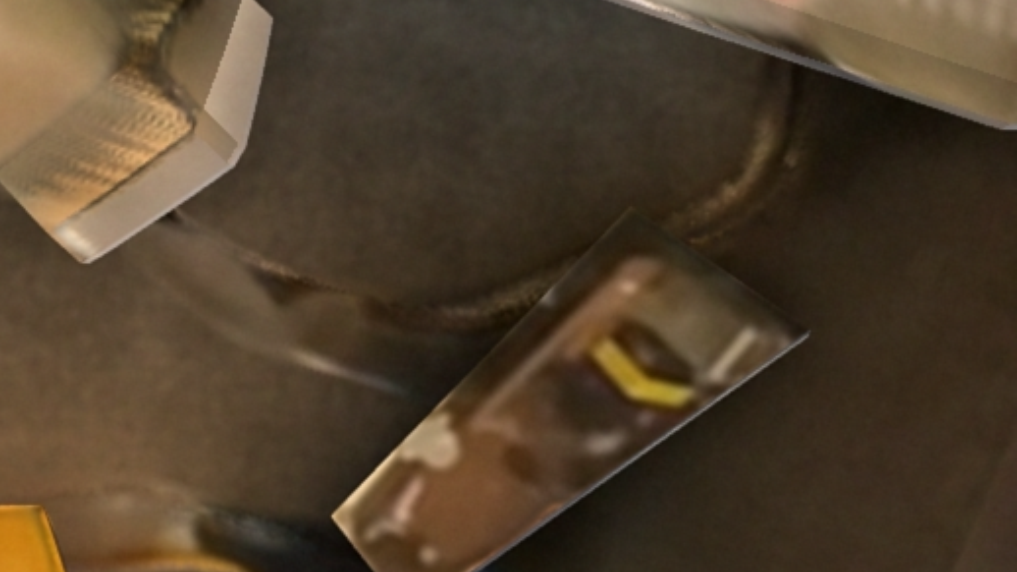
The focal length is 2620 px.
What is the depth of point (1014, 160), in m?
0.472
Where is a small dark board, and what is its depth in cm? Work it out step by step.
Pixel: (644, 346)
Edge pixels: (347, 536), (723, 269)
Span in pixels = sqrt((723 - 347)^2 + (536 - 269)^2) = 461 px
Real span: about 8.2 cm
Depth = focal length * real span / span in pixels = 2620 * 8.2 / 461 = 46.6 cm
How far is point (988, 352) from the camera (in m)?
0.465
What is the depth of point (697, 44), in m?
0.481
